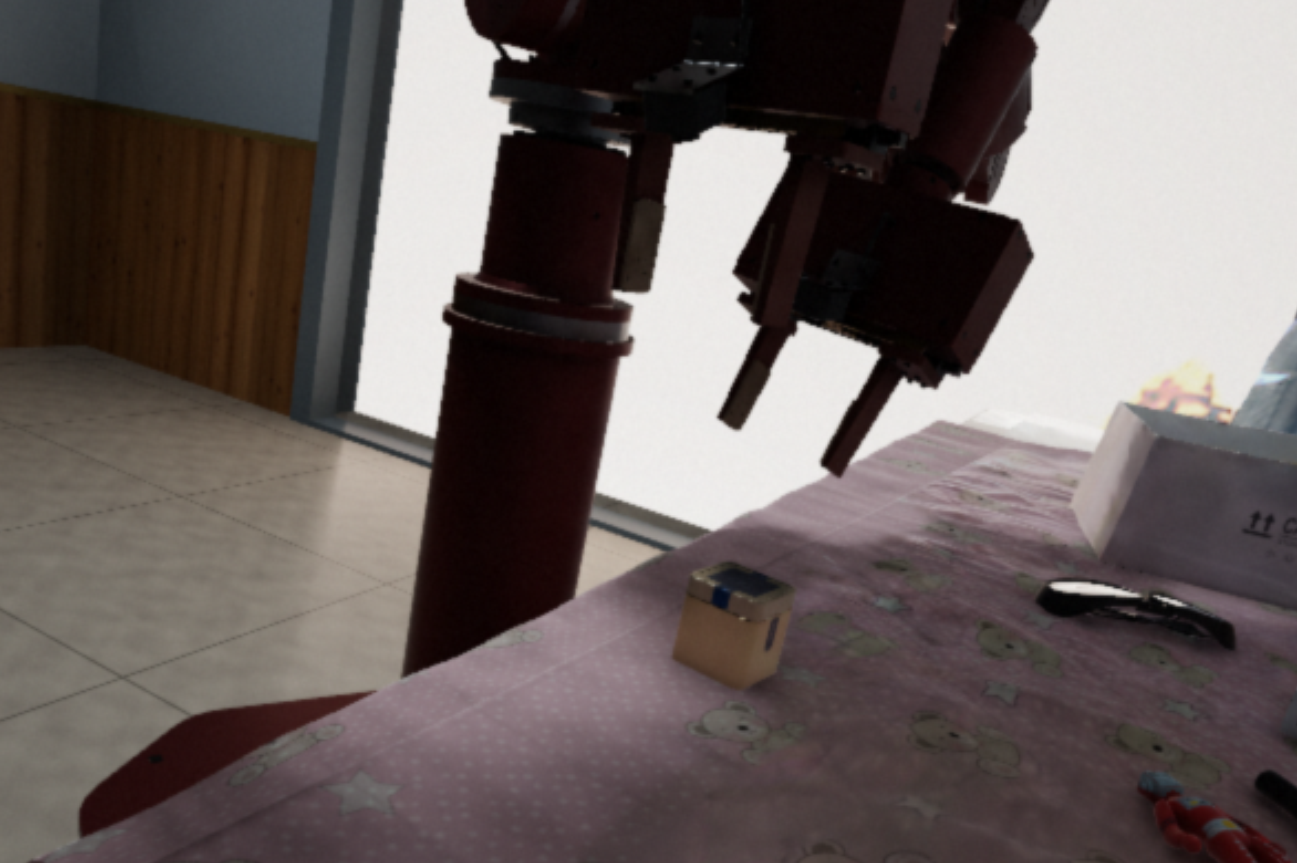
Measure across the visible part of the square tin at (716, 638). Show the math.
Real span ≈ 6.0 cm
Endpoints: (677, 630), (781, 653)
Apparent span = √((781 - 677)² + (653 - 630)²) = 107 px
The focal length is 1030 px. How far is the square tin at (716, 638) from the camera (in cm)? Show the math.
Distance from the camera = focal length × real span / apparent span = 1030 × 6.0 / 107 = 57.8 cm
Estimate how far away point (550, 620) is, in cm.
61.1
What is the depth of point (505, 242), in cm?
72.3
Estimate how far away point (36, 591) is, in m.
1.744
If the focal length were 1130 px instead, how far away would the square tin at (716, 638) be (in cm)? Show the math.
Distance from the camera = focal length × real span / apparent span = 1130 × 6.0 / 107 = 63.4 cm
